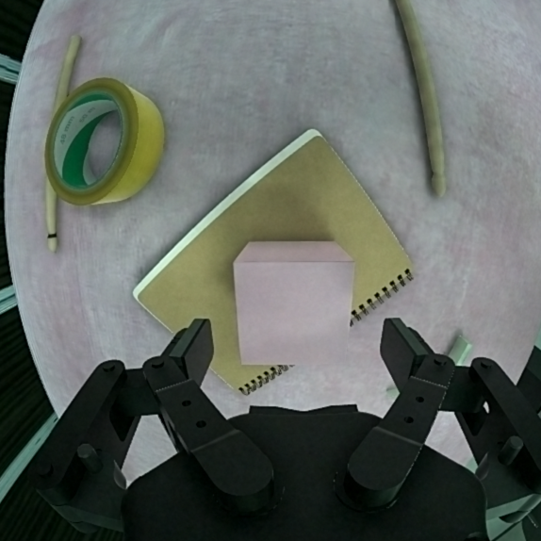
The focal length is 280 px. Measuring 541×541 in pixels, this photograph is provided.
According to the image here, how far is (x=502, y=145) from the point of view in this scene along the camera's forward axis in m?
0.19

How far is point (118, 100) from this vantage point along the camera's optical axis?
0.16 meters

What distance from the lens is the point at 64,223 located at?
0.24m

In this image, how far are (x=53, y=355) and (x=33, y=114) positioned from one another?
0.30m

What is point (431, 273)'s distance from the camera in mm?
228

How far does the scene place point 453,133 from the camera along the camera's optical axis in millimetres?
191

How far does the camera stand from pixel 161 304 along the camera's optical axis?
0.23 m

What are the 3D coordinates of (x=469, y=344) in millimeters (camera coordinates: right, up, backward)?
(202, -76, -225)

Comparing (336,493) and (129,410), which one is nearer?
(336,493)

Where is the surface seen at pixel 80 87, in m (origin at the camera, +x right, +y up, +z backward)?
(-0.157, 0.147, -0.154)

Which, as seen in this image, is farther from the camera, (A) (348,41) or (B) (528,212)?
(B) (528,212)

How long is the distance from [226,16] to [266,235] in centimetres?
20.8

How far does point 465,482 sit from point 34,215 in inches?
15.26

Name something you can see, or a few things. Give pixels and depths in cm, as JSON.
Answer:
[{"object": "yellow tape roll", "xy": [62, 134], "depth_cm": 17.2}, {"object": "wooden drumstick", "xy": [66, 68], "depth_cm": 17.8}, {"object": "pink cube", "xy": [282, 322], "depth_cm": 16.3}]

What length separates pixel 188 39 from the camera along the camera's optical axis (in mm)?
182

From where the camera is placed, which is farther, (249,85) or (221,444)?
(249,85)

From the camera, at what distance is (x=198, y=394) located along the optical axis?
0.225ft

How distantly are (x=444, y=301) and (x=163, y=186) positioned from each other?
283 mm
